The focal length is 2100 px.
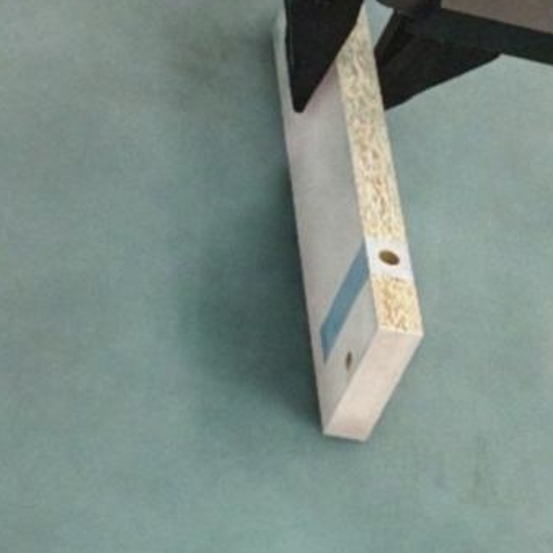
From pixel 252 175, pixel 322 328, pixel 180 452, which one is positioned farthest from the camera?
pixel 252 175

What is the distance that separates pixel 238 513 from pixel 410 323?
82 millimetres

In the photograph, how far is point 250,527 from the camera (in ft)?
2.213

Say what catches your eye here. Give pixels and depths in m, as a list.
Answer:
- board (377, 299): 0.689 m

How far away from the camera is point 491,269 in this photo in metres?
0.807

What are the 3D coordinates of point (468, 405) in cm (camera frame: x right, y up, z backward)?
(6.9, -4.6, -74.9)

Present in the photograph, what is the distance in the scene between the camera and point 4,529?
2.106 ft

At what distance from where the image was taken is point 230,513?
2.218 feet

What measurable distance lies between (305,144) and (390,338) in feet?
0.438

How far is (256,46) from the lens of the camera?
858mm

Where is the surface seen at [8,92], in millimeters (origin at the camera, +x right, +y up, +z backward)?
(-99, 69, -786)

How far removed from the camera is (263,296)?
29.67 inches

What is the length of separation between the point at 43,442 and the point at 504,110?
30.0cm

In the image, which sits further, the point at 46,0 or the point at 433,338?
the point at 46,0

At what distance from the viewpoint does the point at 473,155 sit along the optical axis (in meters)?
0.855

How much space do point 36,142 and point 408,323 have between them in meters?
0.169

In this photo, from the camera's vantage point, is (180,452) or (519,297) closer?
(180,452)

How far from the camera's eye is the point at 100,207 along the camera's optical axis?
2.486 ft
